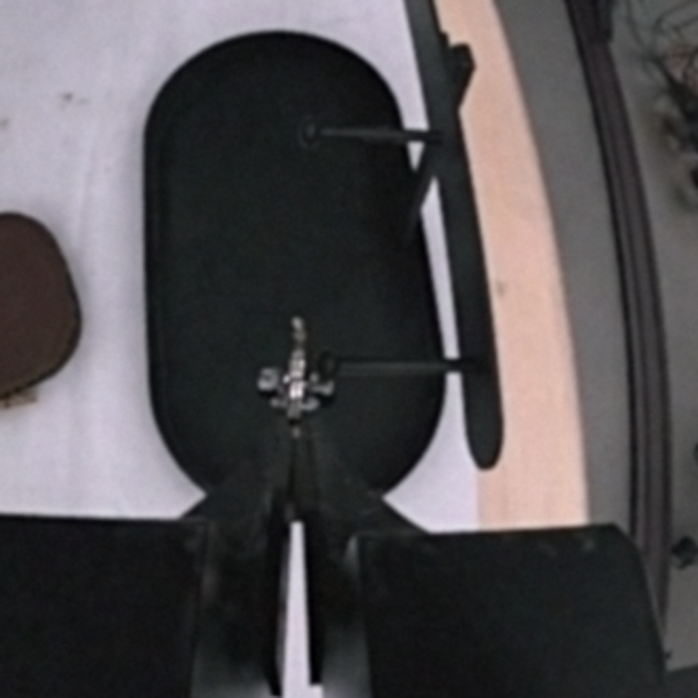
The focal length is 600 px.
**What's the straight distance from the spot at pixel x=215, y=345 over to the spot at pixel x=186, y=251 in inches?**
I'd say 2.4 in.

**depth from camera for the spot at pixel x=238, y=314
Measure in inches.**
13.0 in or so.

**Tell me the distance between the camera and the spot at pixel x=518, y=593. Measure in inches.**
Around 1.3 in.

**From this vantage point, how far off is the spot at pixel x=215, y=345 in inches?**
The camera is 12.8 in from the spot at pixel x=215, y=345.

